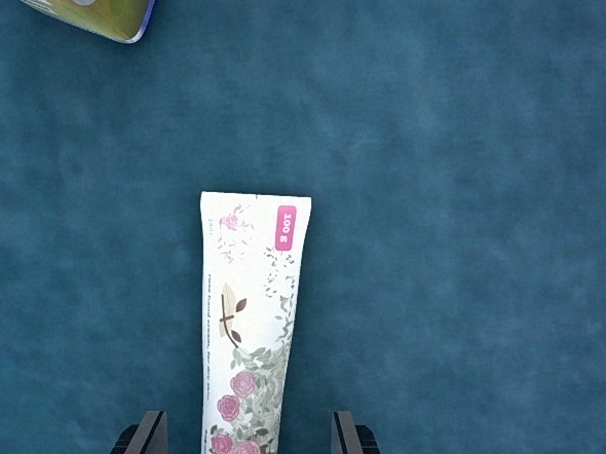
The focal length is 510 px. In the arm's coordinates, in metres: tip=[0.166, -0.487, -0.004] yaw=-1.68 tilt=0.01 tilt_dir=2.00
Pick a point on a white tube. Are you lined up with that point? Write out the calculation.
White tube: at (235, 237)
Spot straight below the gripper: (254, 388)
Offset right in the picture ≈ -0.010 m
Offset up in the picture ≈ 0.069 m
Picture right, in the arm's axes = (cos(yaw), sin(yaw)) = (cos(-1.68), sin(-1.68)) = (-0.109, -0.994)
Picture up, in the arm's axes = (-sin(yaw), cos(yaw)) = (0.994, -0.109)
Move = offset right · picture right + offset up · picture up = -0.010 · (-0.109, -0.994) + 0.069 · (0.994, -0.109) = (0.070, 0.002) m
Target = tip + move = (0.166, -0.487) + (0.070, 0.002) = (0.236, -0.485) m
Length of the move = √(0.070² + 0.002²) = 0.070 m
Lined up (within 0.02 m)? 0.070 ≥ 0.02, so no
